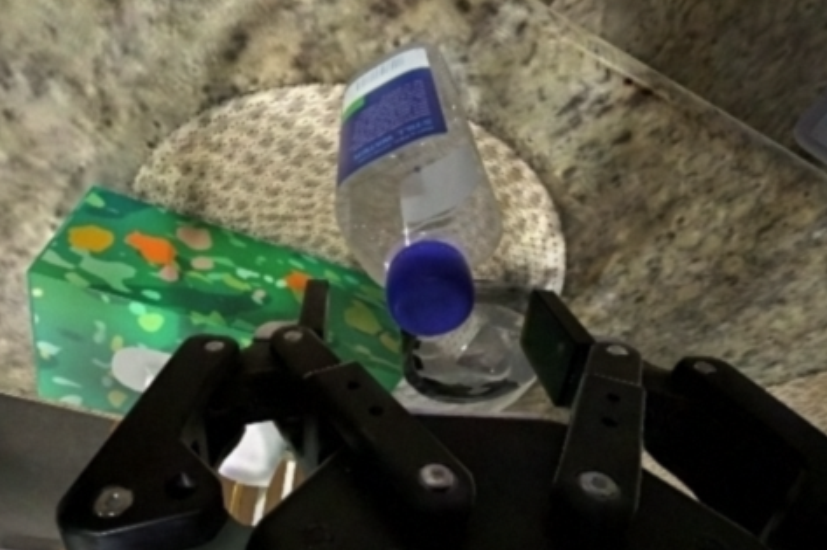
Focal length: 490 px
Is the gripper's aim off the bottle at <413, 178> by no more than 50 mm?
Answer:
Yep
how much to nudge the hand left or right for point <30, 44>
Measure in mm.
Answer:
206 mm left
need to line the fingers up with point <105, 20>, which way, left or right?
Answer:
Left
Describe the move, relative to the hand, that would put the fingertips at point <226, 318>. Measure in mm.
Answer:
102 mm left; 63 mm down; 109 mm forward
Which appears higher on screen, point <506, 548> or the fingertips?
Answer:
The fingertips
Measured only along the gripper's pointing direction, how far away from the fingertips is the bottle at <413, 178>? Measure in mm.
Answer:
Roughly 26 mm
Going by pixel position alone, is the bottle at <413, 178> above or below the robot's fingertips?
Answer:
Above
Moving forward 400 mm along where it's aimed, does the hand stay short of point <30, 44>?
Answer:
Nope
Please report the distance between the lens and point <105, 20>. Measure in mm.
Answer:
Roughly 267 mm
